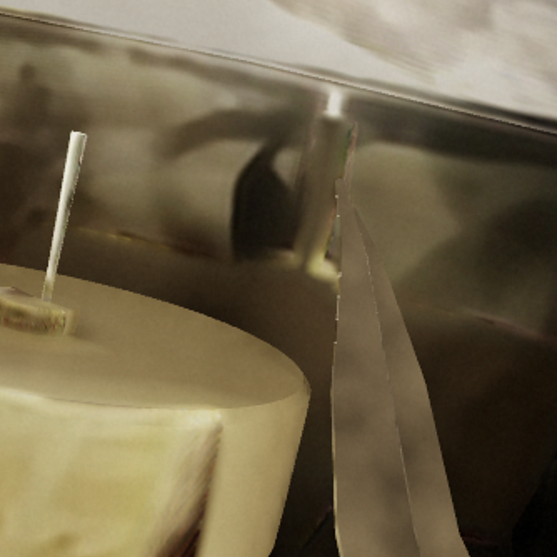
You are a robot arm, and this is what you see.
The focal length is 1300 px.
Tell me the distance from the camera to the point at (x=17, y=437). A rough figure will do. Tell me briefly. Maybe 18 cm.
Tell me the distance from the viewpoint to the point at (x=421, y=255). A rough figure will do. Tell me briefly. Estimated at 28 cm.
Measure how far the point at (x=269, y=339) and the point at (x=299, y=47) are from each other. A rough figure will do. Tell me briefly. Approximately 6 cm.
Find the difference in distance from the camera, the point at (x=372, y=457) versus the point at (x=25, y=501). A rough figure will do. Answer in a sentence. The point at (x=372, y=457) sits 3 cm further back.
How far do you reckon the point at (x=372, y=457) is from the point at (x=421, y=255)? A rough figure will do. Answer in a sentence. I'd say 8 cm.
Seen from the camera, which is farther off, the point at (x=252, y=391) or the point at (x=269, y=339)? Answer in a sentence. The point at (x=269, y=339) is further away.
